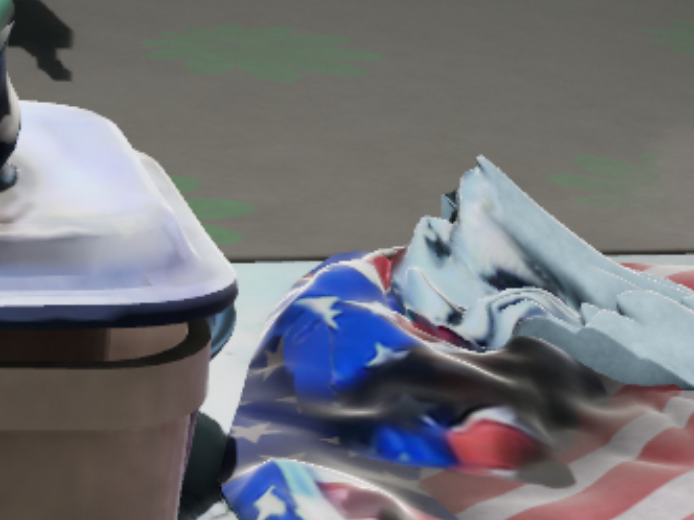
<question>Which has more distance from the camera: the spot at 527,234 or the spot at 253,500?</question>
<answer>The spot at 527,234.</answer>
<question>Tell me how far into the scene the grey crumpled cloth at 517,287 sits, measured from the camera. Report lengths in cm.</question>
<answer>About 144 cm.</answer>
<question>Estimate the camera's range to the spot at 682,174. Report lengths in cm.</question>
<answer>About 183 cm.</answer>
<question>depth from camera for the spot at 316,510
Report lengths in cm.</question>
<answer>About 117 cm.</answer>
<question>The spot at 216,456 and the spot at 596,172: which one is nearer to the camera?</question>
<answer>The spot at 216,456.</answer>
